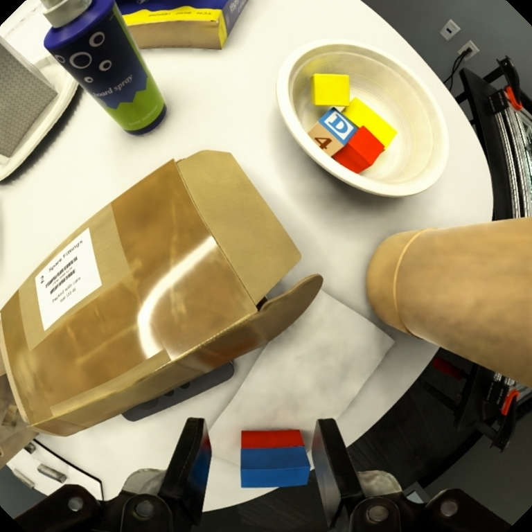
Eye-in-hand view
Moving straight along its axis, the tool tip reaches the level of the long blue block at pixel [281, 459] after 2.9 in.
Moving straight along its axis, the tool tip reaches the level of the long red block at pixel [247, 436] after 4.1 in.
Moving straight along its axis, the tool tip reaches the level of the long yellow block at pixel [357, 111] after 4.7 in.
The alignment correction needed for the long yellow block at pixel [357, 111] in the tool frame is 3.2 in to the right and 7.2 in up.
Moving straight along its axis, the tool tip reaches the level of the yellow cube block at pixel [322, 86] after 4.0 in.
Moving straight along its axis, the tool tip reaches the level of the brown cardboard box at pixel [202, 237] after 2.5 in.
